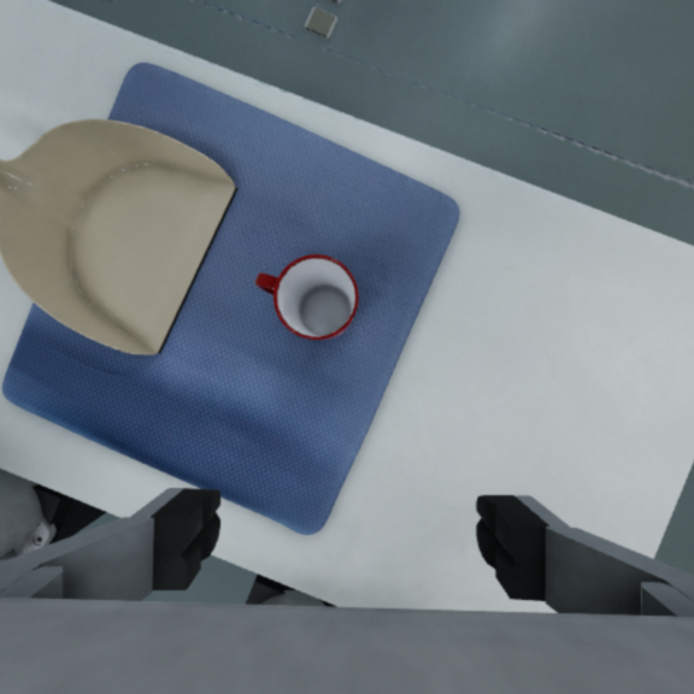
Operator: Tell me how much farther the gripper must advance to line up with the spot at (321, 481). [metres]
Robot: ~0.232 metres
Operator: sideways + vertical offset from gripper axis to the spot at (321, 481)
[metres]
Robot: left: 0.032 metres, then down: 0.101 metres
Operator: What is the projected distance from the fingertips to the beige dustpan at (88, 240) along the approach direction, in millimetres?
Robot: ~225 millimetres
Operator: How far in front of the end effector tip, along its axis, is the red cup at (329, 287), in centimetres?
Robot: ~22.2 centimetres
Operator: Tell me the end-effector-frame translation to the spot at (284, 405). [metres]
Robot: left: 0.074 metres, then down: 0.013 metres, then forward: 0.230 metres
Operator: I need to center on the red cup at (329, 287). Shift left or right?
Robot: left
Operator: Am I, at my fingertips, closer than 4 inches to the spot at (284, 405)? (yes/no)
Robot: no
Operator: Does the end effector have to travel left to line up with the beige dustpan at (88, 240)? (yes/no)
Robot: yes
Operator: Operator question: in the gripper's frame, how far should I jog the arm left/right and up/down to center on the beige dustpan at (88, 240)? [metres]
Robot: left: 0.302 metres, then up: 0.179 metres
